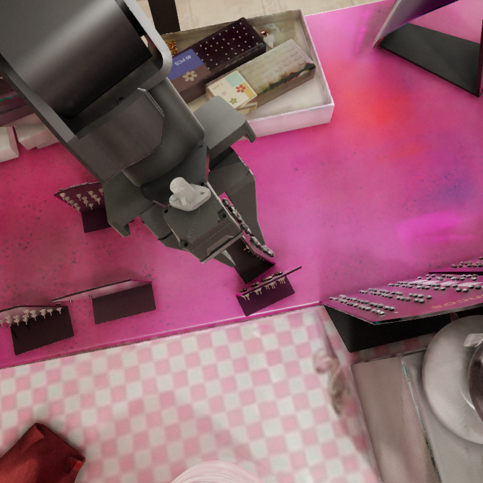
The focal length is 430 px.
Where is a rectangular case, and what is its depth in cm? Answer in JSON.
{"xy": [288, 70], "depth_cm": 46.5}
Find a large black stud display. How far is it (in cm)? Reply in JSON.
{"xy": [383, 312], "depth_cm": 27.0}
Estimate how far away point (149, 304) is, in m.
0.43
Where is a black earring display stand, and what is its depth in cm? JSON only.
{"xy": [127, 290], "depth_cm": 43.1}
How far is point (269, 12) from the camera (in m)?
1.84
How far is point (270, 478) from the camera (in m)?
0.38
